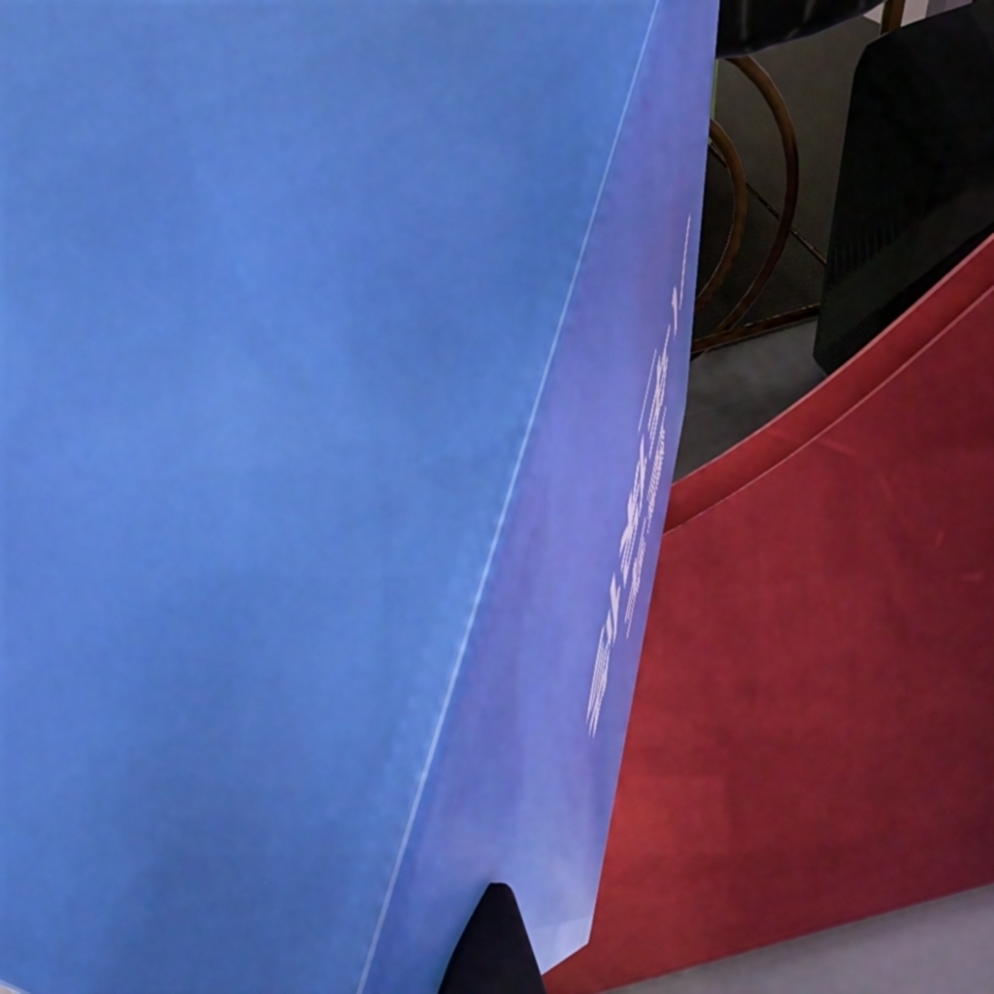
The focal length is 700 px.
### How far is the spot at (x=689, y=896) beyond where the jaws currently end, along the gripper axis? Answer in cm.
about 26.4 centimeters

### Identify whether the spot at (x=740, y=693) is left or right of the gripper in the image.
right

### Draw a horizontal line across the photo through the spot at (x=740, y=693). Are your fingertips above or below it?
below

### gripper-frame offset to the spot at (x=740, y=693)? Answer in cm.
right by 14.6 centimeters, down by 16.9 centimeters and forward by 27.7 centimeters

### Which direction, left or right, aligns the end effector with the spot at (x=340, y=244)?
left

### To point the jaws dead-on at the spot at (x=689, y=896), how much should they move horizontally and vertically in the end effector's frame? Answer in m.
right by 0.128 meters and down by 0.321 meters

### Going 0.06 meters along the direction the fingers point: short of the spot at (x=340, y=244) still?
nope

